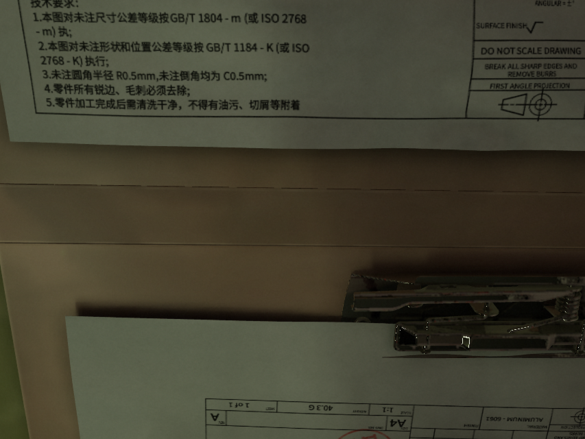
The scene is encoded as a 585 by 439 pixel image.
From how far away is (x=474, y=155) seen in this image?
16.7 centimetres

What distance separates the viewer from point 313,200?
0.565ft

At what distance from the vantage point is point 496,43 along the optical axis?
14.9 centimetres

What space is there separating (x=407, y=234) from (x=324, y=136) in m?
0.042

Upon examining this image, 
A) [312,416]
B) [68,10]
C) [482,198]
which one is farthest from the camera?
[312,416]

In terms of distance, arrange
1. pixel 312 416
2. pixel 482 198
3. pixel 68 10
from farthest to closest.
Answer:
pixel 312 416, pixel 482 198, pixel 68 10

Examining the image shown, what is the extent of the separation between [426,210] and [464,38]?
1.97 inches

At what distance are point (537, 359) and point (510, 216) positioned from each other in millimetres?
51

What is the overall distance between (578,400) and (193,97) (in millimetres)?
158

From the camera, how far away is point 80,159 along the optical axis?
16.8 centimetres

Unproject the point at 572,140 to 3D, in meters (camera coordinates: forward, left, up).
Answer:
(0.156, -0.075, 0.021)

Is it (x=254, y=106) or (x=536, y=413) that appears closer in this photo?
(x=254, y=106)

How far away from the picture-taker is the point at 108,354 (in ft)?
0.605

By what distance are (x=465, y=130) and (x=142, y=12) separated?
9.0cm

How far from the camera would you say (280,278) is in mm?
181

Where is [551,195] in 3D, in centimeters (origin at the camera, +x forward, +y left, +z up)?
(17.2, -7.6, 0.7)

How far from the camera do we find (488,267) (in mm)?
180

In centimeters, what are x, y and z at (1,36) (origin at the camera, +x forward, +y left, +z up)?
(15.3, 7.6, 4.7)

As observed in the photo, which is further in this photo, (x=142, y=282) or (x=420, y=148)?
(x=142, y=282)

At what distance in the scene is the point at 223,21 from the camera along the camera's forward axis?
147mm

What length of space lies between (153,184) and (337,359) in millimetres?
79

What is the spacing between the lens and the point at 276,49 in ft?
0.495

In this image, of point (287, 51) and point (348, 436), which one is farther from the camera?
point (348, 436)
